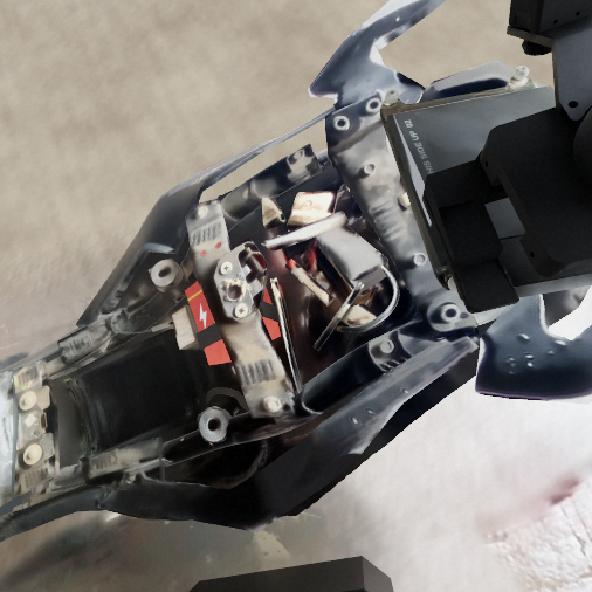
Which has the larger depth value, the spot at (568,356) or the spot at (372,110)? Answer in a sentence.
Comparing the spot at (372,110) and the spot at (568,356), the more distant object is the spot at (372,110).
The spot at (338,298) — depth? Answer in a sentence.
The spot at (338,298) appears at a camera distance of 13.9 in.
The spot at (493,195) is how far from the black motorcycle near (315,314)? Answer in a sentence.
The black motorcycle near (315,314) and the spot at (493,195) are 8.6 in apart.
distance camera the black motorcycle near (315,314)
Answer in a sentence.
The distance from the camera to the black motorcycle near (315,314) is 14.5 in.
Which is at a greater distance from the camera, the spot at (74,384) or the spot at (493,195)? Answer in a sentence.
As for the spot at (74,384) and the spot at (493,195), the farther away is the spot at (74,384).
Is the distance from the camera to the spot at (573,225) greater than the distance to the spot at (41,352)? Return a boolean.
False
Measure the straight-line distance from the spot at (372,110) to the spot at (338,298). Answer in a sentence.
The segment joining the spot at (372,110) and the spot at (338,298) has a length of 6.6 in.
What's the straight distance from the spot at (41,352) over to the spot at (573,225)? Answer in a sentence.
Going straight from the spot at (41,352) to the spot at (573,225) covers 26.8 in.
